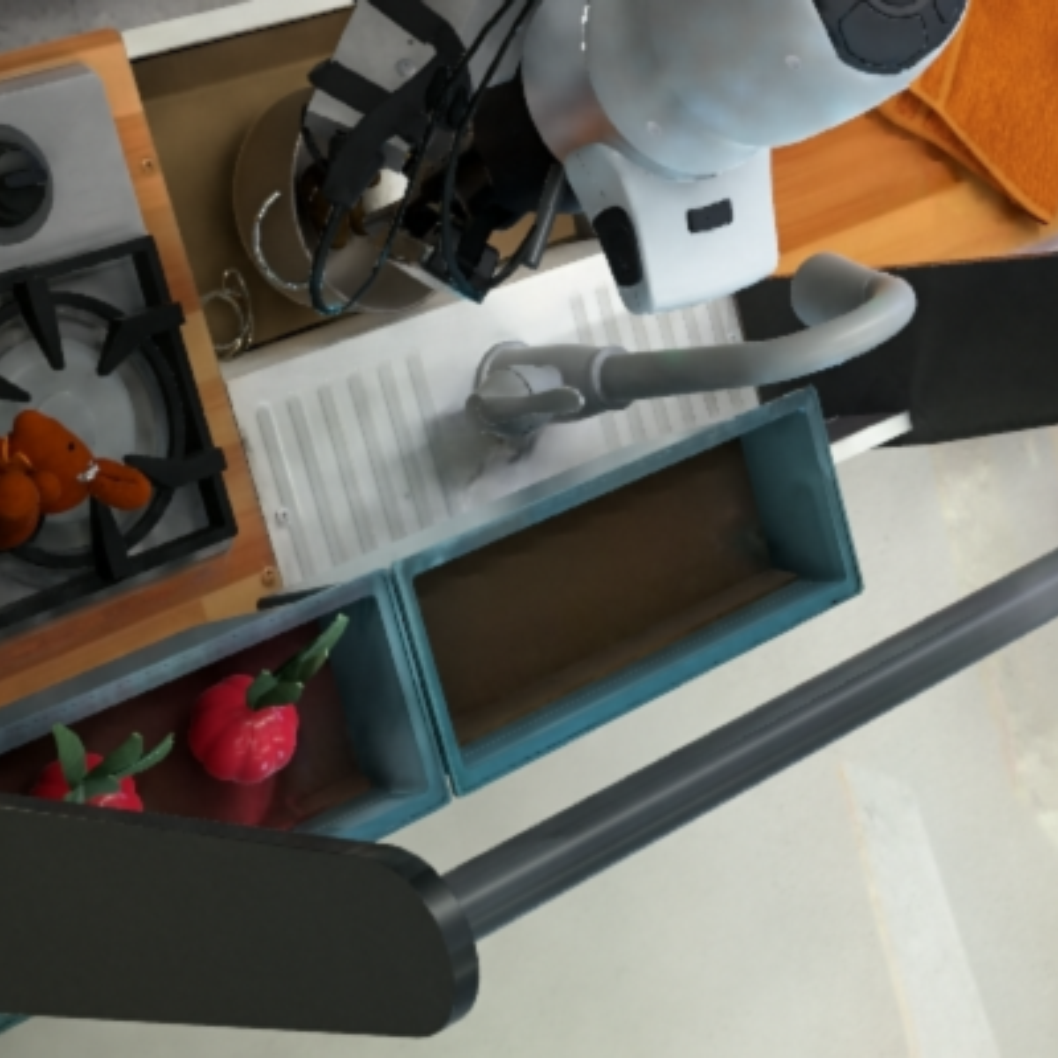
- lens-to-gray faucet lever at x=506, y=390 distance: 133 cm
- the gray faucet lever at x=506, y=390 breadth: 3 cm
